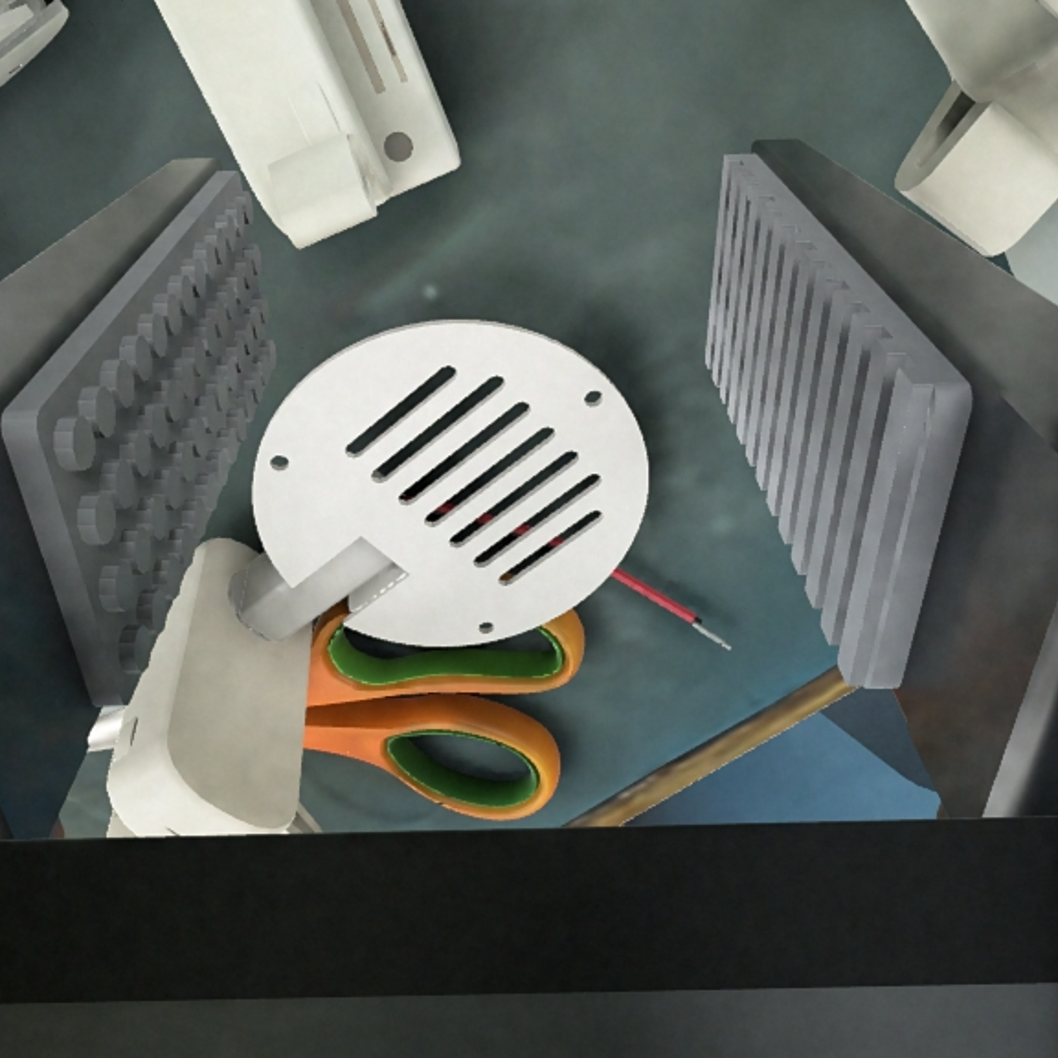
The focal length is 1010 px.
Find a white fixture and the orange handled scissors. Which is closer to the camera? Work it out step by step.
White fixture: at (351, 540), depth ≈ 21.7 cm
Orange handled scissors: at (333, 711), depth ≈ 28.6 cm
Compare the depths: 21.7 < 28.6
Closer: white fixture
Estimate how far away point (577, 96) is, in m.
0.181
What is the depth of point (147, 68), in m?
0.194
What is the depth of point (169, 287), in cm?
7.7
